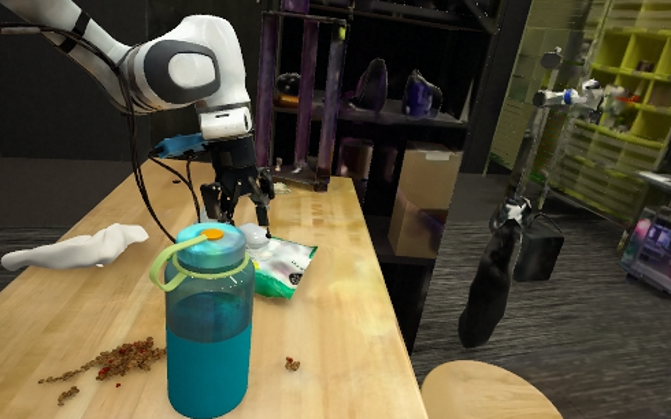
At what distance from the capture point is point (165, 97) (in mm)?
592

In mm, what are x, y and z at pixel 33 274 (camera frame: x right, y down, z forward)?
(-478, 103, 679)

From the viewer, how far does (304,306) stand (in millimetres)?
697

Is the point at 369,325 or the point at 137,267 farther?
the point at 137,267

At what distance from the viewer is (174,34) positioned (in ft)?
1.99

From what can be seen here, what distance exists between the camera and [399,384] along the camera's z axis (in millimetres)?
566

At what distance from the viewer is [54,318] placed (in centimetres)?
59.5

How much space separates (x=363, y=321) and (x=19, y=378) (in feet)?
1.48

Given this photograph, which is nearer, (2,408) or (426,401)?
(2,408)

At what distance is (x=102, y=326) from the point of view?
23.33 inches

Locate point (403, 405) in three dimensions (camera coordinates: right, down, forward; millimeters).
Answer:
(85, 247, 533)

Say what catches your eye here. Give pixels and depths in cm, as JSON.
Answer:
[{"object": "purple stand", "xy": [332, 102], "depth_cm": 108.6}, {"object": "white tissue", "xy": [106, 252], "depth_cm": 69.9}, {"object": "blue water bottle", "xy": [221, 296], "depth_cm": 41.4}]

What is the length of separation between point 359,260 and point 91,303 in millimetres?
469

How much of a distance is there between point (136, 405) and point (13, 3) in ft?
1.61

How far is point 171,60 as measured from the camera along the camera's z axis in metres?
0.58

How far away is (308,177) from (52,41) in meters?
0.71

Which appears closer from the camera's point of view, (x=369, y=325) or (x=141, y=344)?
(x=141, y=344)

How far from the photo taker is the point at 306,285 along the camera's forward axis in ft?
2.47
